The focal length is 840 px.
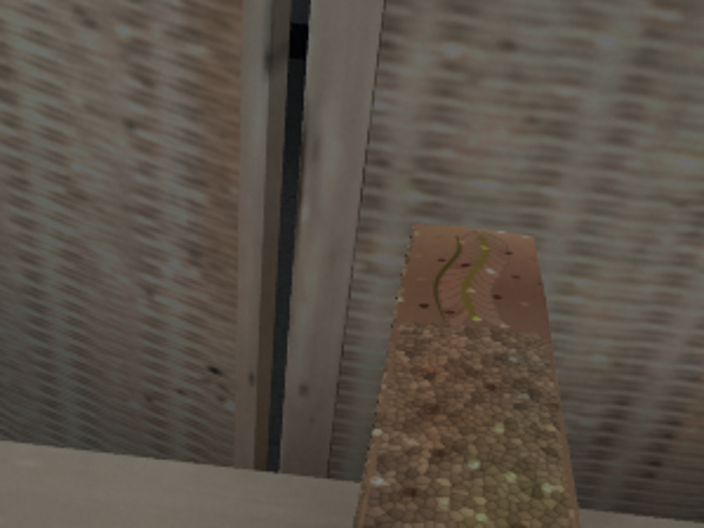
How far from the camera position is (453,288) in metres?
0.206

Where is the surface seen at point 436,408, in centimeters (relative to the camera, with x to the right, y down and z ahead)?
(1.6, 2.7, 16.0)

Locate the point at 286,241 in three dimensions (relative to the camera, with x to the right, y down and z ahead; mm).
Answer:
(-123, -43, 1660)

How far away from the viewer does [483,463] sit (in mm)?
145

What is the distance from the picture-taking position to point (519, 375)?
170 mm

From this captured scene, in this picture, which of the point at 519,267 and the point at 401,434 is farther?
the point at 519,267

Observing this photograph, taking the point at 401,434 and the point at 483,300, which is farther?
the point at 483,300

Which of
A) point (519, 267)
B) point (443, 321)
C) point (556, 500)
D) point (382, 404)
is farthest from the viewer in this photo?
point (519, 267)

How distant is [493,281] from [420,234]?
0.117 ft

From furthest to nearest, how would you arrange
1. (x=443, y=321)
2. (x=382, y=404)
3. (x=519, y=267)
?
(x=519, y=267) > (x=443, y=321) > (x=382, y=404)

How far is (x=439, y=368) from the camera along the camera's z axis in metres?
0.173

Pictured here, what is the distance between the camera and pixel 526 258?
224 mm

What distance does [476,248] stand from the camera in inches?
9.00

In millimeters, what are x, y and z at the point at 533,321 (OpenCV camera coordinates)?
(42, 14, 192)

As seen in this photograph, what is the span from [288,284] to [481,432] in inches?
56.16

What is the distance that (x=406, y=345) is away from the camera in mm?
182

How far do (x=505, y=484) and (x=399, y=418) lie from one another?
25mm

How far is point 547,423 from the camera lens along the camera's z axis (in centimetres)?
15.6

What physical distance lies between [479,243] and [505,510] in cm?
10.7

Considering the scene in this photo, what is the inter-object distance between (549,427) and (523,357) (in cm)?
2.5

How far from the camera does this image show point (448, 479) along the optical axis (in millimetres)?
141
